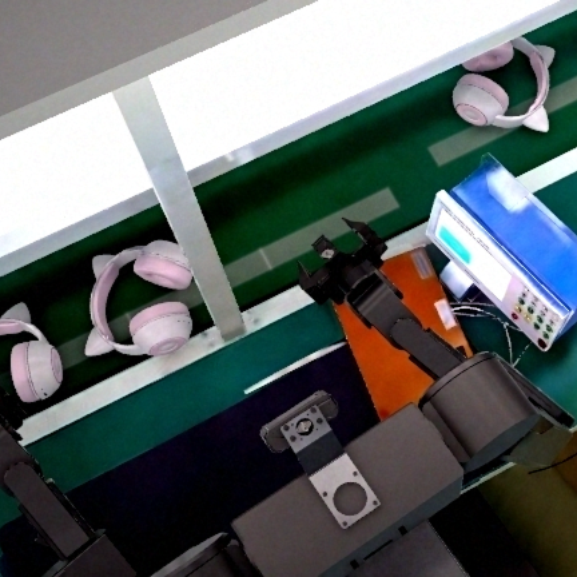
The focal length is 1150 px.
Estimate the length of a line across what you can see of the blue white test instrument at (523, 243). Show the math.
Real size ≈ 18.2 cm
Edges: (480, 288), (554, 213)
Size in the image = √((554 - 480)² + (288 - 213)²) = 105 px
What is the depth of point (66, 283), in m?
1.976
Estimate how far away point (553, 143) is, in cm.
210.8
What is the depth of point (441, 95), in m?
2.141
